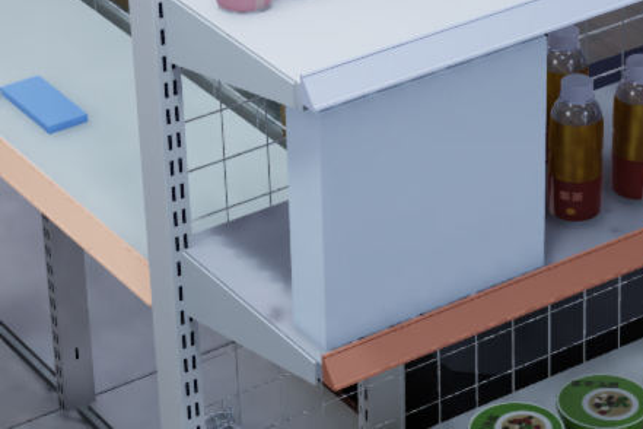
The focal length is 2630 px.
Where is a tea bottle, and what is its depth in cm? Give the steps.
Pixel: (570, 153)
Opposite edges: (575, 72), (575, 221)
Size in the image = 221 − 72 = 149 px
Real size ≈ 17.8 cm
Distance from the camera = focal length × real size ÷ size in the image = 2630 × 17.8 ÷ 149 = 314.2 cm
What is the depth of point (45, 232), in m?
4.190
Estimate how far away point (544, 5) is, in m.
2.831
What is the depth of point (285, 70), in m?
2.713
